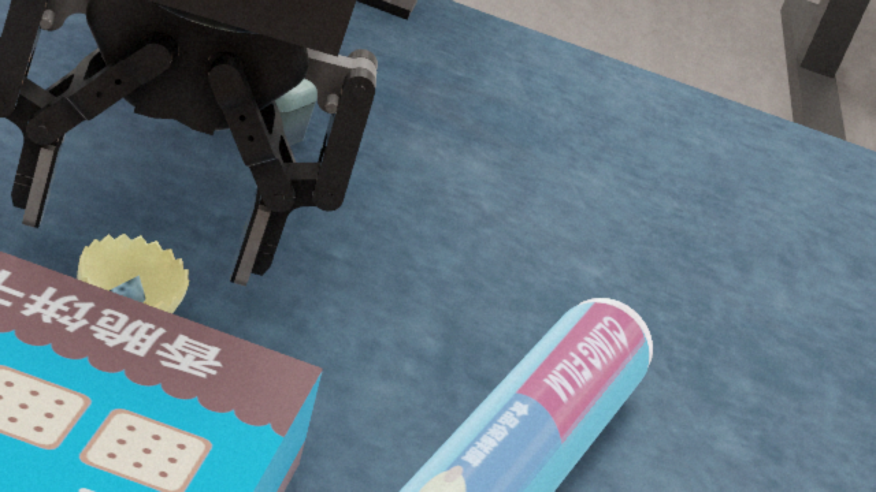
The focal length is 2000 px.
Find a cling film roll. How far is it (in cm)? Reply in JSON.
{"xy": [497, 450], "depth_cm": 73.7}
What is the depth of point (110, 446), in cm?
65.8
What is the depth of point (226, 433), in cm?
68.3
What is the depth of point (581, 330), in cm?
83.3
